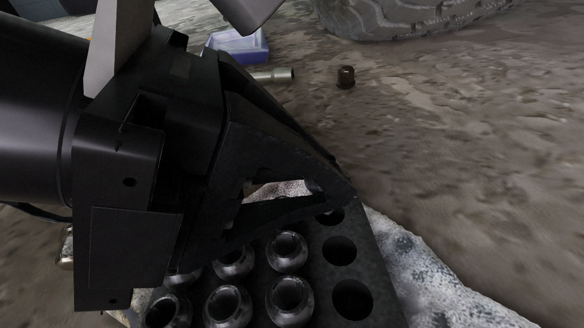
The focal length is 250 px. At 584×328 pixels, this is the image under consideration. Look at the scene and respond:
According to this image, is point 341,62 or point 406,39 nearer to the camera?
point 341,62

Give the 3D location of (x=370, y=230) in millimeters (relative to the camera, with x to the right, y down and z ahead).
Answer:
(43, 38, 143)

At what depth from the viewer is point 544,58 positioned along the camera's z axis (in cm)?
32.8

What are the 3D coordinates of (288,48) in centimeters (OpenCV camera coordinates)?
(-1.1, -24.5, 53.0)

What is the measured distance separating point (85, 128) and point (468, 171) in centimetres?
23.1

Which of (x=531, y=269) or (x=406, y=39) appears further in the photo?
(x=406, y=39)

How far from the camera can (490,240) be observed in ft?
0.502

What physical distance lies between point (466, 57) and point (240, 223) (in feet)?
1.344

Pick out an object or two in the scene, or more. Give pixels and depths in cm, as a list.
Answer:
- silver socket extension bar [287,76]: 37.0 cm

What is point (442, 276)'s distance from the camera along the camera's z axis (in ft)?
0.430

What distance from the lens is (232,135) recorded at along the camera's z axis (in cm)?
6.3

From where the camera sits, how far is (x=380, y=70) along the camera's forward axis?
0.372 metres

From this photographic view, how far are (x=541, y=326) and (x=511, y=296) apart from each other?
14 mm

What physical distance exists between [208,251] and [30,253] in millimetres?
204

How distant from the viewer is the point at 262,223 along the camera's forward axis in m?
0.105

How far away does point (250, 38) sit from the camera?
60.4 cm

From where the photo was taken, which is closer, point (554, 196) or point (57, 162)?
point (57, 162)

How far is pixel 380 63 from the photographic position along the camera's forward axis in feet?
1.285
